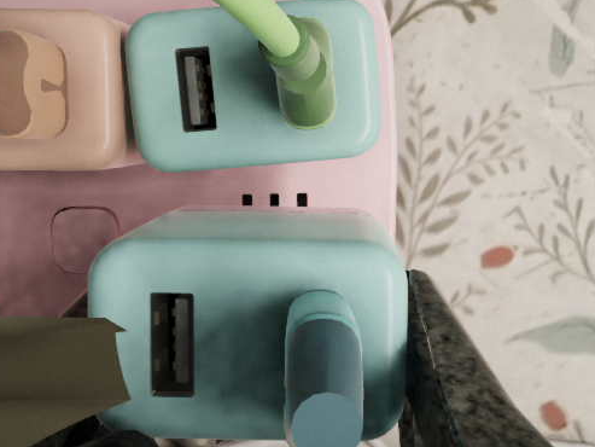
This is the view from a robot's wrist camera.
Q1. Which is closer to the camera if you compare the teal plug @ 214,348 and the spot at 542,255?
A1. teal plug @ 214,348

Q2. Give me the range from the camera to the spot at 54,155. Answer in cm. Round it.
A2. 11

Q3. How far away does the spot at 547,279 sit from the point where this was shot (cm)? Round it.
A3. 19

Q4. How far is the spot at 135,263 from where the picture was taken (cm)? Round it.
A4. 9

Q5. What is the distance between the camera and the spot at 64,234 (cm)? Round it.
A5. 16

